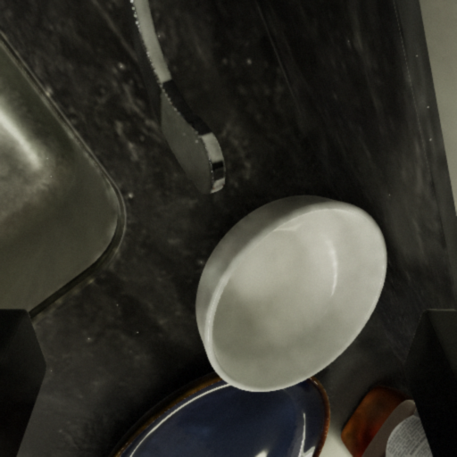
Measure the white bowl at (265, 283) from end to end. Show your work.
Physical span ≈ 13.2 cm
Endpoints: (211, 365), (365, 211)
Span in the image = √((365 - 211)² + (365 - 211)²) = 218 px
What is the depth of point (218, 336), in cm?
31.7
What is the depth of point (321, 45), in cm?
23.0
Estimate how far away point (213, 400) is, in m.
0.369
